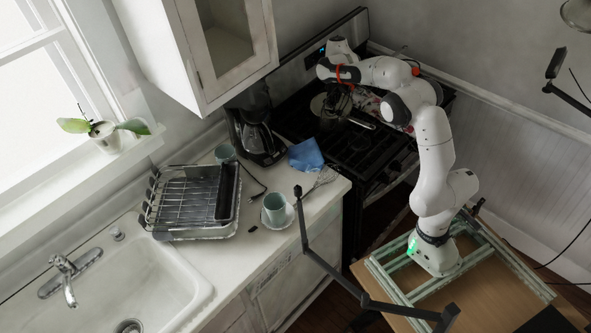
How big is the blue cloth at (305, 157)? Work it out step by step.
Actual size ≈ 15.0 cm
Opposite edges: (289, 164), (320, 151)
Size in the image = √((320 - 289)² + (164 - 151)²) = 34 px
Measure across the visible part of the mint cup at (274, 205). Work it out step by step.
Actual size ≈ 13.3 cm
Opposite edges: (274, 192), (274, 225)
Size in the image = 225 - 192 = 33 px
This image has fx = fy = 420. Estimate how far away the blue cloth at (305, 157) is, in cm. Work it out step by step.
Distance = focal length · actual size / size in the image = 420 · 15.0 / 34 = 185.3 cm
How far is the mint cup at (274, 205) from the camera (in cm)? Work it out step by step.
Distance = focal length · actual size / size in the image = 420 · 13.3 / 33 = 169.3 cm
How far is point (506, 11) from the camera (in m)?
1.770
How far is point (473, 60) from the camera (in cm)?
202.1
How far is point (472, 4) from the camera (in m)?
1.860
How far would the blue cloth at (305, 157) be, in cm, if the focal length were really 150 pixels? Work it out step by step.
Distance = focal length · actual size / size in the image = 150 · 15.0 / 34 = 66.2 cm
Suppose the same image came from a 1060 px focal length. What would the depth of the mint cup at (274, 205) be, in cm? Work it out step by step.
Distance = focal length · actual size / size in the image = 1060 · 13.3 / 33 = 427.2 cm
